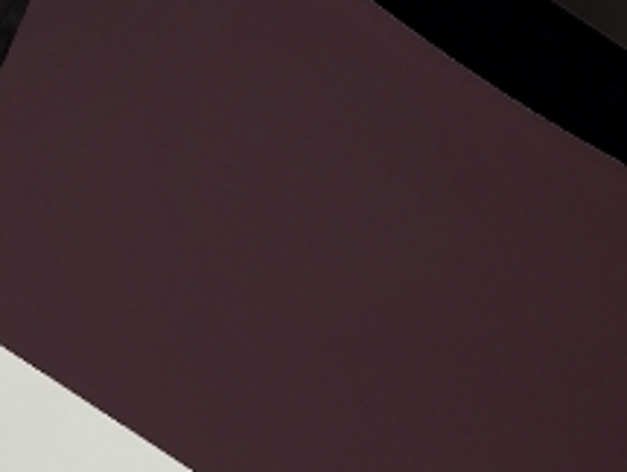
<question>What's the depth of the spot at pixel (392,115) in this frame? A rough figure will do.</question>
<answer>2.3 m.</answer>
<question>What distance is the spot at pixel (258,295) from the camera at? A rough figure will do.</question>
<answer>2.2 m.</answer>
<question>Estimate how far from the lens the spot at pixel (48,120) is. A rough figure will do.</question>
<answer>2.1 m.</answer>
<question>What depth would a depth sensor at the camera report for the spot at pixel (214,246)? A rough figure will do.</question>
<answer>2.2 m.</answer>
<question>I'd like the distance from the camera to the spot at pixel (494,298). A rough figure will do.</question>
<answer>2.3 m.</answer>
<question>Now find how far the spot at pixel (48,120) is from the spot at pixel (494,298). A rough figure will do.</question>
<answer>0.2 m.</answer>
<question>The spot at pixel (258,295) is how far from the spot at pixel (91,132)? A rough figure will do.</question>
<answer>0.1 m.</answer>
<question>How much distance separates the camera from the spot at pixel (281,321)? A rough figure will do.</question>
<answer>2.2 m.</answer>
